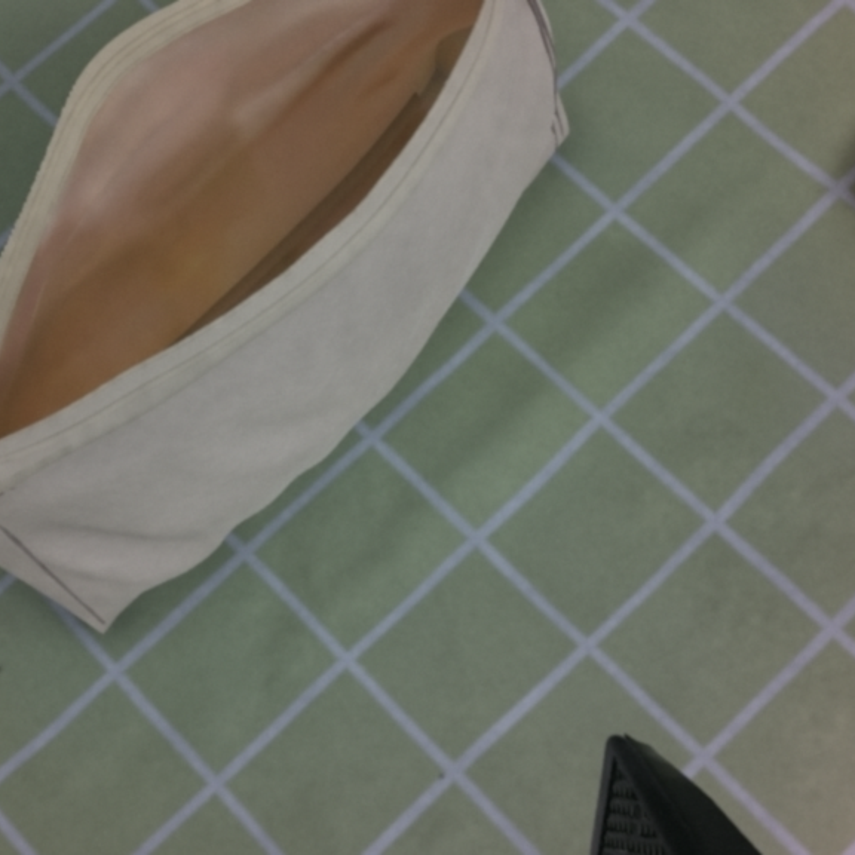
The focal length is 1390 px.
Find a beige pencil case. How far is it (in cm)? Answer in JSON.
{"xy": [94, 400], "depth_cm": 28.3}
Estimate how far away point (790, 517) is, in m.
0.367
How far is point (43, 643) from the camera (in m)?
0.377
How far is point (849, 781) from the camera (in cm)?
34.7
